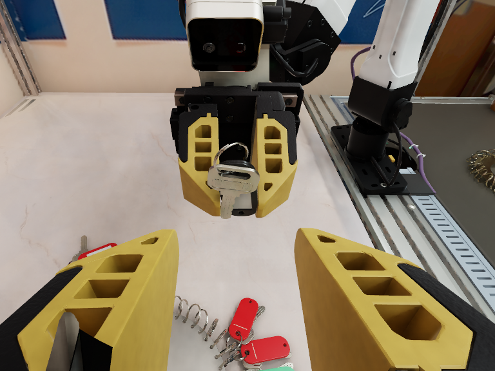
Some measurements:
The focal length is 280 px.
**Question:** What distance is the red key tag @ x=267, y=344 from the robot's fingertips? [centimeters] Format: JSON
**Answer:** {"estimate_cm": 24}

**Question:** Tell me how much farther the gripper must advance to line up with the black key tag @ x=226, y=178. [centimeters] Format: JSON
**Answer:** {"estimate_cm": 5}

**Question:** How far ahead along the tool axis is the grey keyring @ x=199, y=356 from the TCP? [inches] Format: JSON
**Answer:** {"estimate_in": 2}

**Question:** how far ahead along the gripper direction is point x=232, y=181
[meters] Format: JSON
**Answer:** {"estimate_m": 0.05}

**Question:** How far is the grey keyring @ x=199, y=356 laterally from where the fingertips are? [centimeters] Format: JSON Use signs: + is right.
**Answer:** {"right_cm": -3}

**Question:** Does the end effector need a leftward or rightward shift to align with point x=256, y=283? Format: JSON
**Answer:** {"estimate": "right"}

